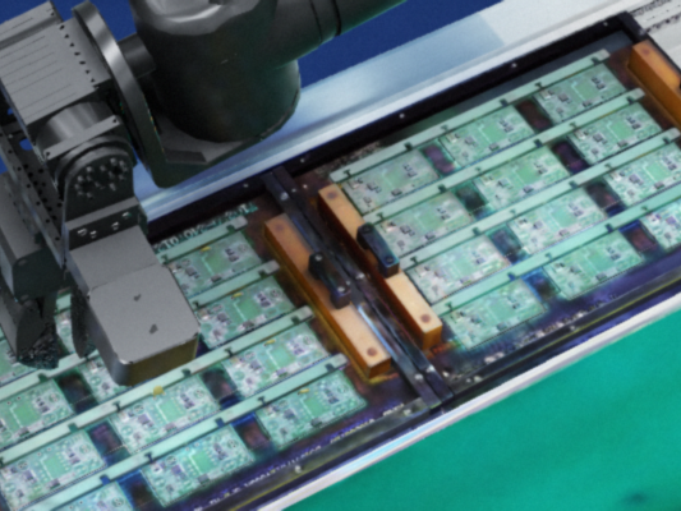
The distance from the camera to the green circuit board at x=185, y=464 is 1.24 m.
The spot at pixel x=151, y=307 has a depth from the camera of 0.94 m.
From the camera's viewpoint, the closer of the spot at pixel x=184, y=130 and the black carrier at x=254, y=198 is the spot at pixel x=184, y=130.
